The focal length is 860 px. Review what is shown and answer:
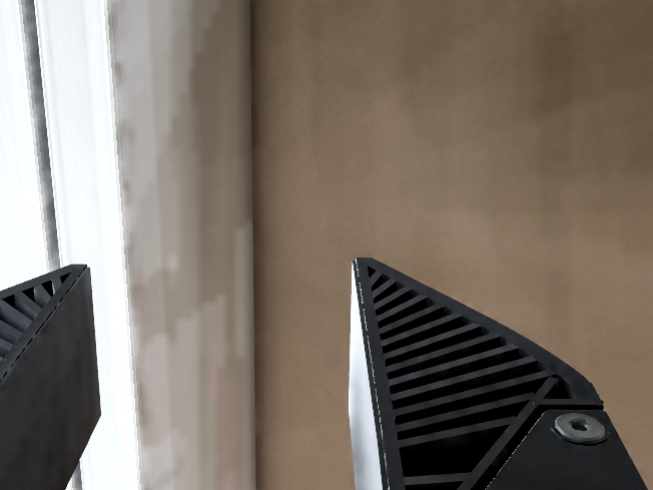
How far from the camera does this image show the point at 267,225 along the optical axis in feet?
0.694

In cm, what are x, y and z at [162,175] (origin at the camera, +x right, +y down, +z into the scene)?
(-3.4, -1.4, 18.0)

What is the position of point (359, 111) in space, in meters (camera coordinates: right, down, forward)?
(0.007, -0.029, 0.189)

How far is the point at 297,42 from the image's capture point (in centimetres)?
19.1

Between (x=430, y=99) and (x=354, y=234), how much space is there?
0.123 ft

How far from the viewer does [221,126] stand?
19.4 cm

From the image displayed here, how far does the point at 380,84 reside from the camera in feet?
0.605

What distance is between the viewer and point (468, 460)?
0.089 metres

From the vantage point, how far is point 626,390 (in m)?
0.178

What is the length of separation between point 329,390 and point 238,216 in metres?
0.050

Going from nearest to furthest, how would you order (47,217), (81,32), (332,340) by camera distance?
(81,32) < (47,217) < (332,340)

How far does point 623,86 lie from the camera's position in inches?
6.28

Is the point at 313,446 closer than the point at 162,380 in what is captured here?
No

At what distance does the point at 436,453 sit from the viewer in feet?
0.284

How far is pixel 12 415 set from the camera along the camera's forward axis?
0.100 meters

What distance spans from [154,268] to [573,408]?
11.1cm

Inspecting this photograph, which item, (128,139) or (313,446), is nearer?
(128,139)

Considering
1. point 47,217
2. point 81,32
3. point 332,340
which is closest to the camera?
point 81,32

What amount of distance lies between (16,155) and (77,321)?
7.1cm

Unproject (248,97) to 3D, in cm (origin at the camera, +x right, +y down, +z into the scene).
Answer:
(-1.8, -3.4, 20.1)

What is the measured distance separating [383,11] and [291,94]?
0.030m

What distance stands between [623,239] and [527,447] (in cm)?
9.4

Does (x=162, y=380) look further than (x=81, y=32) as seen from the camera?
Yes
